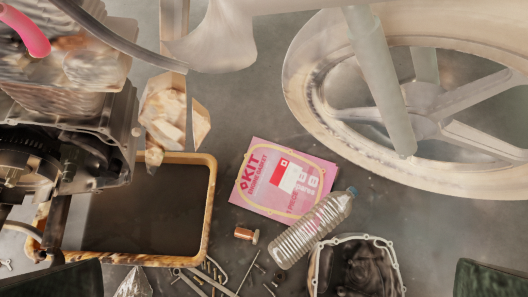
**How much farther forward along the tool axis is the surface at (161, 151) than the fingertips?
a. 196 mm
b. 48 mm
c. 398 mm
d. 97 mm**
c

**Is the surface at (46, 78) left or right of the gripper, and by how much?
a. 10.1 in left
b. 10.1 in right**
a

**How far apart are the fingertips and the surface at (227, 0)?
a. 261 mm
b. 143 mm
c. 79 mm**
a

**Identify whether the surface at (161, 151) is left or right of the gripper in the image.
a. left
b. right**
a

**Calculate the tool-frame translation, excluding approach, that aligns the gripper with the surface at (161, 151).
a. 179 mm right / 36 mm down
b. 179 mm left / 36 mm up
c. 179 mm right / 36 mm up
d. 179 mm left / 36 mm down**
d

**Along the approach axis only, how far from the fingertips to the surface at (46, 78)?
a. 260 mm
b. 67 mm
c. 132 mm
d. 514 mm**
a

